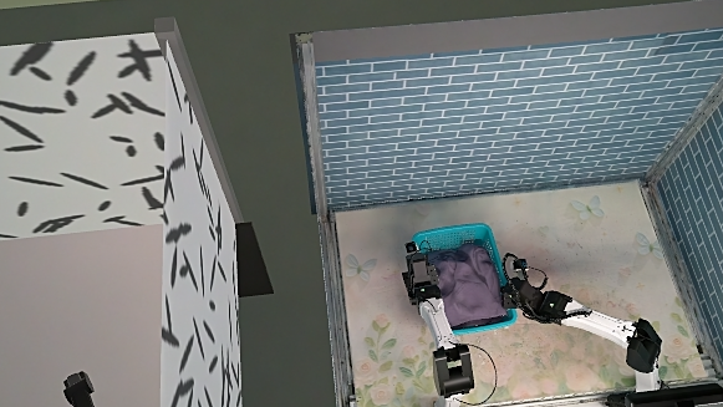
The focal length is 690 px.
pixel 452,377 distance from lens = 6ft
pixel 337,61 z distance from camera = 6ft
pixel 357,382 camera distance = 7ft
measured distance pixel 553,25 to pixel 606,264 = 3ft
